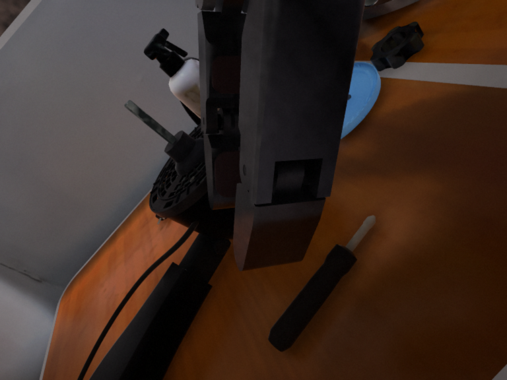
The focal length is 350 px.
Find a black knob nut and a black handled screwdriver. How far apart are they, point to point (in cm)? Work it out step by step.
Black knob nut: pixel (383, 51), depth ≈ 36.7 cm
Black handled screwdriver: pixel (282, 332), depth ≈ 23.0 cm
Difference in the image plane ≈ 26.7 cm
Depth difference = 36.7 - 23.0 = 13.7 cm
Distance = √(difference in the image plane² + depth difference²) = √(26.7² + 13.7²) = 30.0 cm
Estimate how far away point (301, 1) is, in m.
0.109
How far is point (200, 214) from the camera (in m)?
0.301
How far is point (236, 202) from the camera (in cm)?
17.3
